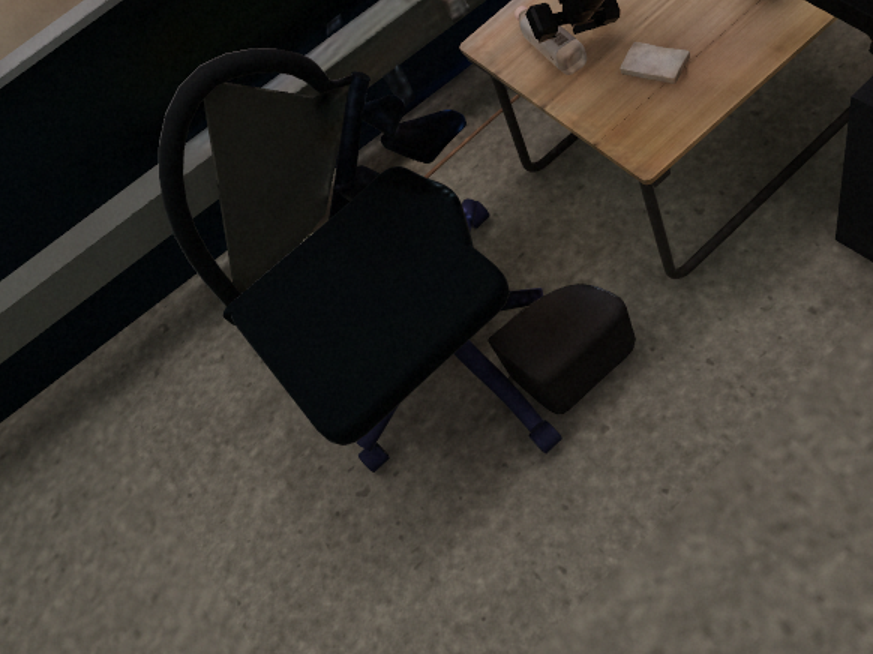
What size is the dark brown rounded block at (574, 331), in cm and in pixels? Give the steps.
Actual size ≈ 28.5 cm
Endpoints: (518, 383), (614, 295)
Size in the image = √((614 − 518)² + (383 − 295)²) = 130 px
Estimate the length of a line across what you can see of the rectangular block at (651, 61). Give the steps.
Actual size ≈ 11.8 cm
Endpoints: (625, 56), (683, 67)
Size in the image = √((683 − 625)² + (67 − 56)²) = 59 px
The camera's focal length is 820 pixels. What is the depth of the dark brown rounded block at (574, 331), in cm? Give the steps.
Distance = focal length × actual size / size in the image = 820 × 28.5 / 130 = 179.8 cm
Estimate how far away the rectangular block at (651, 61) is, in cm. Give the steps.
Distance = focal length × actual size / size in the image = 820 × 11.8 / 59 = 164.0 cm
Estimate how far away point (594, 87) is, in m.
1.599
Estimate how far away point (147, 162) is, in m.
2.021
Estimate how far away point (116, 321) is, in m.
2.276
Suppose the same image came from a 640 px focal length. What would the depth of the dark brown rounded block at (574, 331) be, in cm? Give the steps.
Distance = focal length × actual size / size in the image = 640 × 28.5 / 130 = 140.3 cm
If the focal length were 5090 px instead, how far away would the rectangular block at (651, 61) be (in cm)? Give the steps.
Distance = focal length × actual size / size in the image = 5090 × 11.8 / 59 = 1018.0 cm
